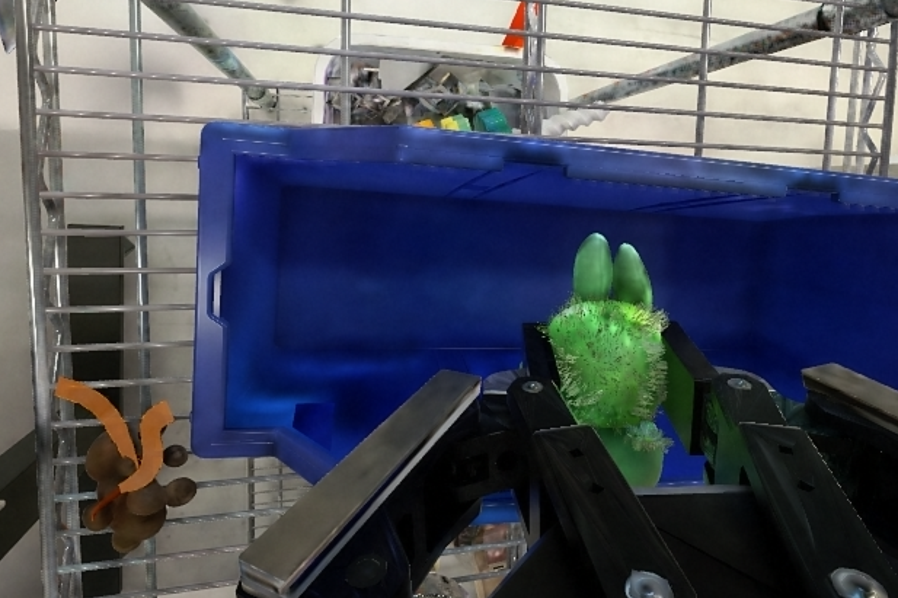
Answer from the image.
distance camera to the brown plush toy near (134, 453): 0.26 m
Image up/down needed from the gripper's centerline for the brown plush toy near (134, 453): down
sideways offset of the brown plush toy near (134, 453) from fingertips: 0.21 m to the left
